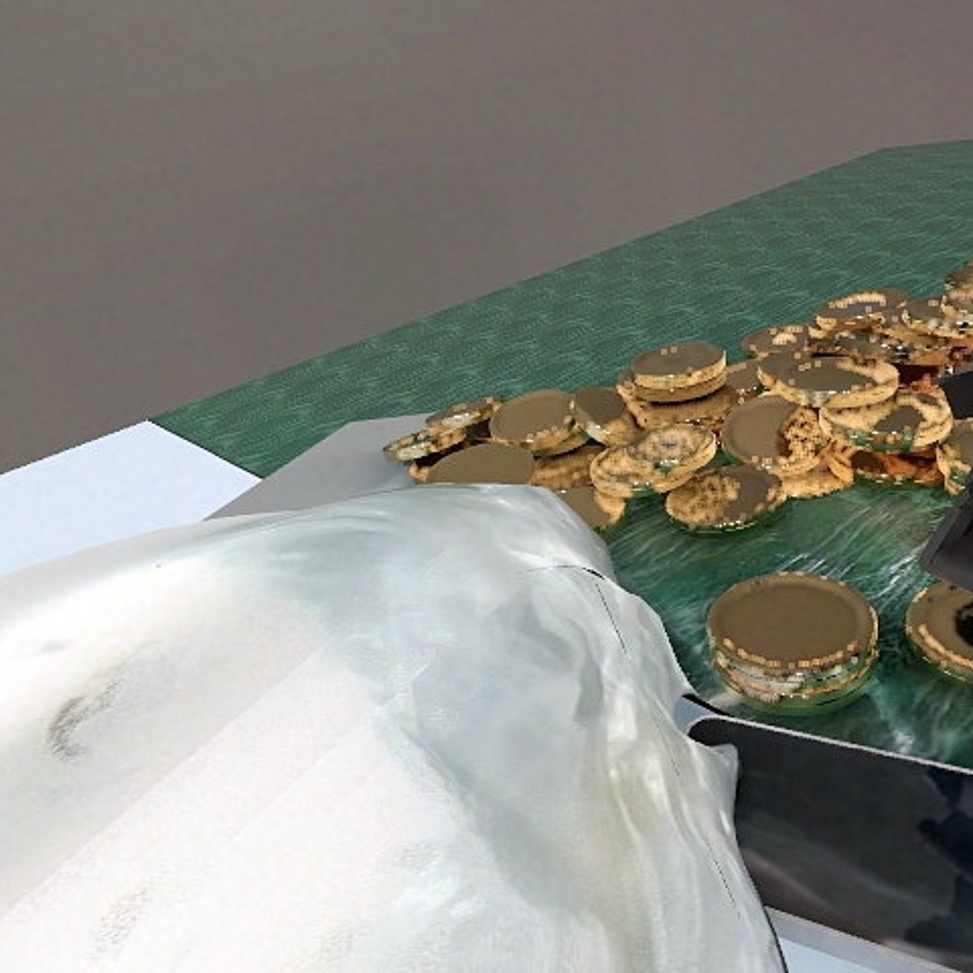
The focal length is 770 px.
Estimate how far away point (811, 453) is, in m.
0.497
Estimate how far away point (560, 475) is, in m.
0.561
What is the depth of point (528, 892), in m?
0.201
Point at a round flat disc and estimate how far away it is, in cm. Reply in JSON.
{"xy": [686, 438], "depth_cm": 51.9}
